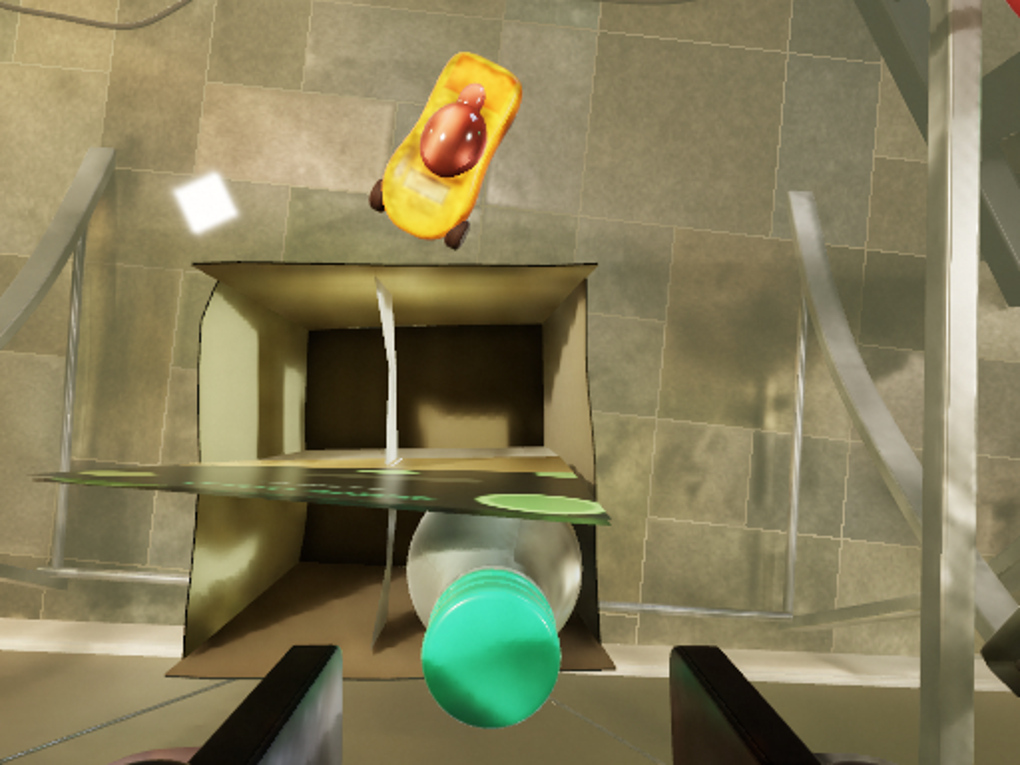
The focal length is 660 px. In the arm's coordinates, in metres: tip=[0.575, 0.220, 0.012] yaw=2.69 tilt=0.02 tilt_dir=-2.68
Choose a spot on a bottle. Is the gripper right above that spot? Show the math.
Bottle: at (485, 660)
Where the gripper would land: (505, 662)
Error right in the image: about -0.004 m
Error up in the image: about 0.000 m
Image right, in the arm's axes = (cos(yaw), sin(yaw)) = (cos(2.69), sin(2.69)) = (-0.900, 0.436)
Image up, in the arm's axes = (-sin(yaw), cos(yaw)) = (-0.436, -0.900)
Move = error right * image right + error up * image up = -0.004 * (-0.900, 0.436) + 0.000 * (-0.436, -0.900) = (0.004, -0.002) m
Target = tip + move = (0.575, 0.220) + (0.004, -0.002) = (0.579, 0.218) m
Length of the move = sqrt(0.004^2 + (-0.002)^2) = 0.004 m
Lined up (within 0.02 m)? 0.004 < 0.02, so yes
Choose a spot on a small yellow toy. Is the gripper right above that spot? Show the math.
Small yellow toy: at (477, 120)
Where the gripper would land: (505, 662)
Error right in the image: about -0.010 m
Error up in the image: about 0.161 m
Image right, in the arm's axes = (cos(yaw), sin(yaw)) = (cos(2.69), sin(2.69)) = (-0.900, 0.436)
Image up, in the arm's axes = (-sin(yaw), cos(yaw)) = (-0.436, -0.900)
Move = error right * image right + error up * image up = -0.010 * (-0.900, 0.436) + 0.161 * (-0.436, -0.900) = (-0.061, -0.149) m
Target = tip + move = (0.575, 0.220) + (-0.061, -0.149) = (0.514, 0.071) m
Length of the move = sqrt((-0.061)^2 + (-0.149)^2) = 0.161 m
Lined up (within 0.02 m)? 0.161 >= 0.02, so no
